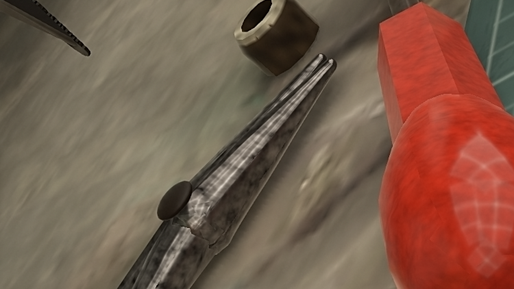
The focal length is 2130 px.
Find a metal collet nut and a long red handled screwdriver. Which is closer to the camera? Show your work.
Metal collet nut: at (265, 29), depth ≈ 52.8 cm
Long red handled screwdriver: at (497, 177), depth ≈ 35.5 cm
Depths: 35.5 < 52.8
Closer: long red handled screwdriver
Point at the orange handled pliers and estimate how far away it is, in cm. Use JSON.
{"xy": [180, 255], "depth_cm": 47.8}
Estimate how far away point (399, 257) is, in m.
0.360
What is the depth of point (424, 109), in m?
0.392
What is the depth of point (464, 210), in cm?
35.1
